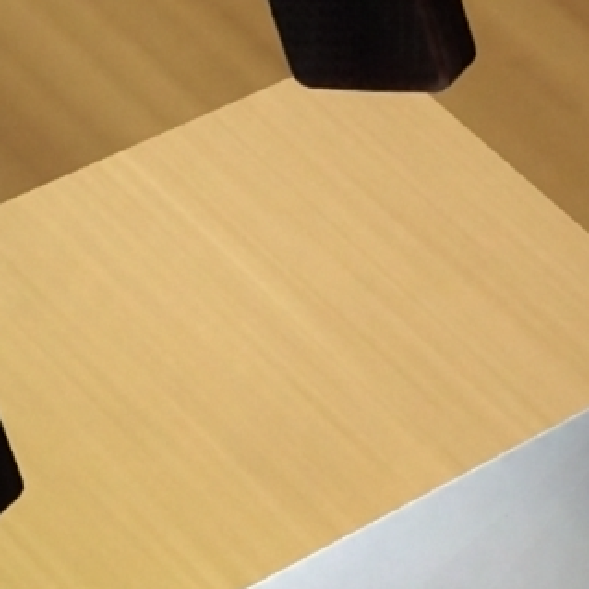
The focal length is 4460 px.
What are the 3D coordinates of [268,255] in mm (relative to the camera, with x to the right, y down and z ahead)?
(-14, -21, 2409)

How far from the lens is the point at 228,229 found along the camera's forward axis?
2.423m

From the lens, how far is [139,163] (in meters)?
2.460

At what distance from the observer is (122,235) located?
241.5 centimetres

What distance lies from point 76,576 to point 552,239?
368mm

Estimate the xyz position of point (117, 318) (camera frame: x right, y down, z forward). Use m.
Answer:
(-0.094, 0.013, 2.365)

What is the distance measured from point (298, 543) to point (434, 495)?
1196 millimetres

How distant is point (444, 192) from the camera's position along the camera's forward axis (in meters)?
2.456

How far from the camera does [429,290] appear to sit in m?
2.395

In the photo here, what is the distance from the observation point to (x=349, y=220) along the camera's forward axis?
2.434m

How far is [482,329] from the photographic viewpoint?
2.375 meters

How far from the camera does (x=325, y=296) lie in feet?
7.833

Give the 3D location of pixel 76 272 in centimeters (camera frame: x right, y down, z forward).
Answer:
(-11.7, -1.2, 239.1)

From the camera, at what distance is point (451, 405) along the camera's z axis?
233.0 cm
